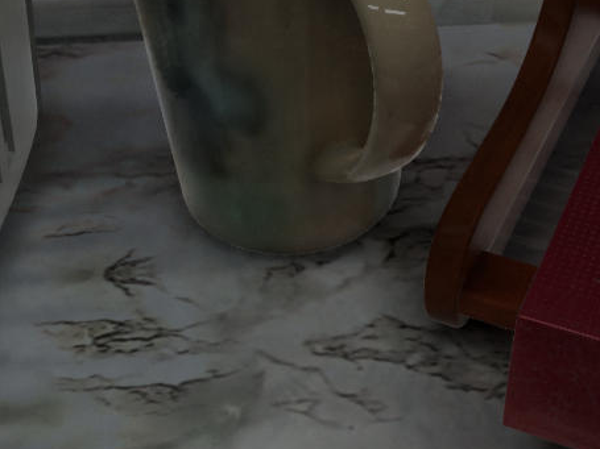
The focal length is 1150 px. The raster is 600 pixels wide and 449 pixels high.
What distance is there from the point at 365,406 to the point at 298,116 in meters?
0.09

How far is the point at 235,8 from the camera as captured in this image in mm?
304

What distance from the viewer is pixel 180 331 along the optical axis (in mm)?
359

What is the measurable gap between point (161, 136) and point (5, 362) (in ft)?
0.36

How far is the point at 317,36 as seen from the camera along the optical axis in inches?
12.25

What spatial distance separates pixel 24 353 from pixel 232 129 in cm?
9.4

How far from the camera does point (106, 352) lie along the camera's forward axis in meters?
0.35

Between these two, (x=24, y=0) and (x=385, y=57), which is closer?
(x=385, y=57)

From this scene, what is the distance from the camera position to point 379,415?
0.33m

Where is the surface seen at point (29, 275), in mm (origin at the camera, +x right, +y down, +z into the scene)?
(-87, 17, 379)

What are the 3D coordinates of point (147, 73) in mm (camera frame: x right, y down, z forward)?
(-60, -59, 455)

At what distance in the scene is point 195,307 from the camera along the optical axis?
0.36 meters

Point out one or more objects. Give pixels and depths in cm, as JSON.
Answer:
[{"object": "beige mug", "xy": [322, 23], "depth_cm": 30.8}]

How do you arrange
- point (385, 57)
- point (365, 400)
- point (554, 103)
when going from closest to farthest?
point (385, 57) < point (365, 400) < point (554, 103)

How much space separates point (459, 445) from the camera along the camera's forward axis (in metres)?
0.32

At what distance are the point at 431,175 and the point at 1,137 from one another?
14.5cm

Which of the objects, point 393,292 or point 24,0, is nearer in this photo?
point 393,292

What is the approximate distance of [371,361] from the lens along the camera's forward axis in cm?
34.6
